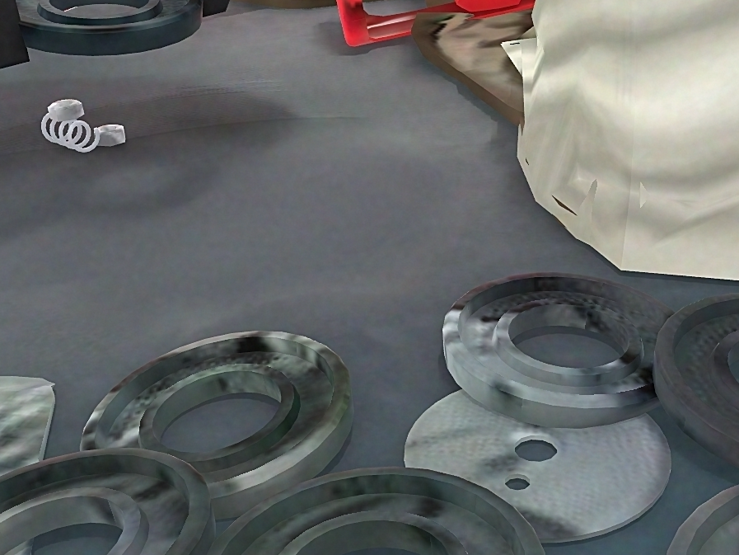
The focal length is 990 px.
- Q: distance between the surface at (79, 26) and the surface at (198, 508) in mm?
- approximately 127 millimeters
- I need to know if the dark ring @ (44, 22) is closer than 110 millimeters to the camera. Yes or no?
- no
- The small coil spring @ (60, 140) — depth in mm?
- approximately 324 millimeters
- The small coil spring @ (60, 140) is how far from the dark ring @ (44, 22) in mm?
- approximately 103 millimeters
